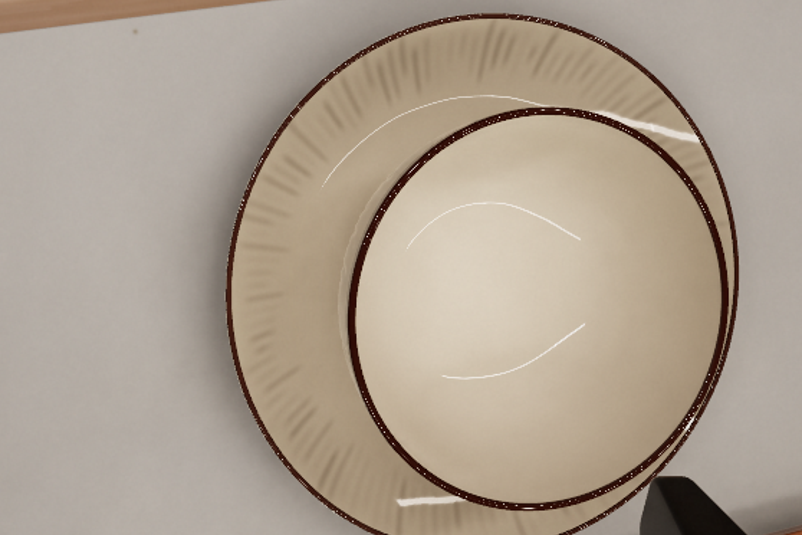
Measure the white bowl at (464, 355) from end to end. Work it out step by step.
Actual size ≈ 11.8 cm
Edges: (359, 396), (712, 219)
Apparent size = √((712 − 359)² + (396 − 219)²) = 395 px
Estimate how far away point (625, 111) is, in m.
0.321
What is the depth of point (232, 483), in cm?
32.0
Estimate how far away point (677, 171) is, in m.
0.267
